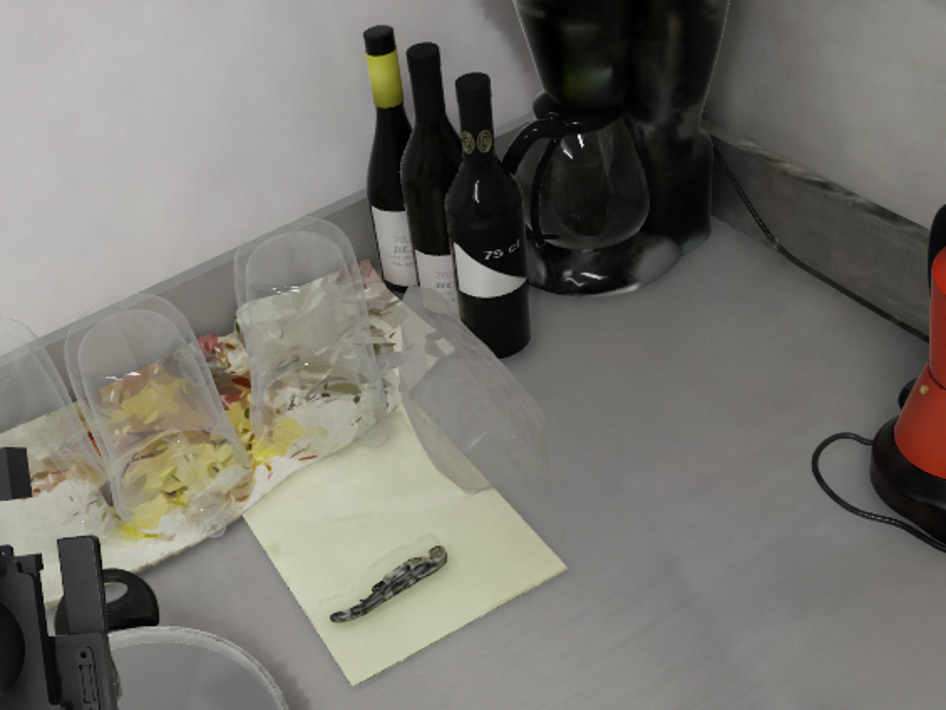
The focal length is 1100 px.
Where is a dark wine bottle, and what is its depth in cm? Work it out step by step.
Location: (469, 213)
Opposite edges: (447, 218), (523, 211)
Apparent span = √((523 - 447)² + (218 - 211)²) = 76 px
Physical span ≈ 7.2 cm
Depth = focal length · physical span / apparent span = 1100 · 7.2 / 76 = 104.2 cm
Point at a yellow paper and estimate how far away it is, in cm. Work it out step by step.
Location: (347, 535)
Opposite edges: (300, 605), (471, 494)
Apparent span = √((471 - 300)² + (605 - 494)²) = 204 px
Physical span ≈ 19.1 cm
Depth = focal length · physical span / apparent span = 1100 · 19.1 / 204 = 103.0 cm
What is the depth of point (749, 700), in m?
0.829
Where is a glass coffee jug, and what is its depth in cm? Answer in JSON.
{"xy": [601, 190], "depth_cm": 113.6}
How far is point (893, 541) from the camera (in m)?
0.909
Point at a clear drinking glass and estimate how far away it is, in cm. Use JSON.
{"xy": [109, 359], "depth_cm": 89.6}
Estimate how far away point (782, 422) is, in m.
1.021
